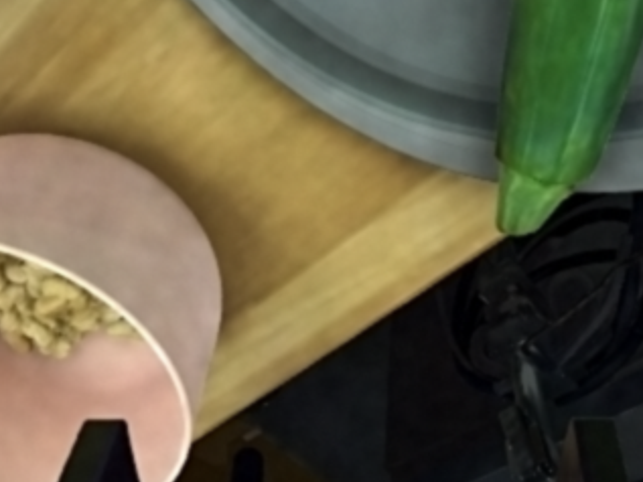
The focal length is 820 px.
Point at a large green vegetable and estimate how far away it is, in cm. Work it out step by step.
Position in the image: (593, 27)
Edges: (507, 30), (638, 52)
Size in the image = √((638 - 507)² + (52 - 30)²) = 133 px
Physical size ≈ 3.8 cm
Distance from the camera = focal length × physical size / size in the image = 820 × 3.8 / 133 = 23.4 cm
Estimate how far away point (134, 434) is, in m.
0.32
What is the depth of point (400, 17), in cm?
26.8
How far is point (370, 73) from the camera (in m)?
0.28
